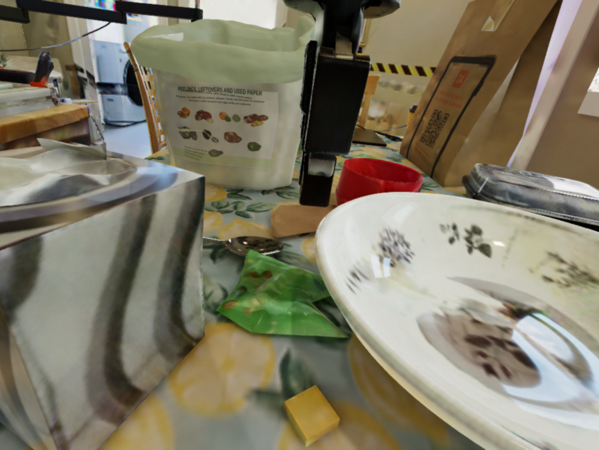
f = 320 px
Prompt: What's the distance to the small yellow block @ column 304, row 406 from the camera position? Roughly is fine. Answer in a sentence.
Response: The camera's distance to the small yellow block @ column 304, row 406 comes out to 19 cm.

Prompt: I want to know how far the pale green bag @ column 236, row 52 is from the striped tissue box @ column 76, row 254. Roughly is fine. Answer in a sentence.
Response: The pale green bag @ column 236, row 52 and the striped tissue box @ column 76, row 254 sit about 37 cm from each other.

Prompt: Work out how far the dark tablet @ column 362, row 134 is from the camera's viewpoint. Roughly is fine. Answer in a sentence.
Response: The dark tablet @ column 362, row 134 lies at roughly 111 cm from the camera.

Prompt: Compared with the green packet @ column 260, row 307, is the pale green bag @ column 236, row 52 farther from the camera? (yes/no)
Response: yes

